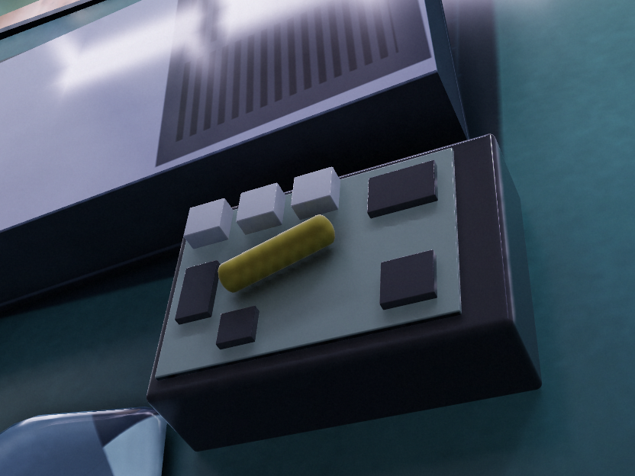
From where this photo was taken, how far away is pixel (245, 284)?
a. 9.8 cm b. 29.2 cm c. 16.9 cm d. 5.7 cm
b.
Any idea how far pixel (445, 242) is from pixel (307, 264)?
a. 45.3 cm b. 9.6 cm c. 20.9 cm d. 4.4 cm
d.
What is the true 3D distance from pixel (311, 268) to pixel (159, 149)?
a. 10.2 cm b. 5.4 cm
a.
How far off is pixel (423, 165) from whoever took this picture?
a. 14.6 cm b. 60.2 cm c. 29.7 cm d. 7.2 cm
c.
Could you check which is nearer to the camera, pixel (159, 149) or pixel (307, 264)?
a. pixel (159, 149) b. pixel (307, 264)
b.
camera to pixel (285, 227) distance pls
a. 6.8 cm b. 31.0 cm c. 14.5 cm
b.
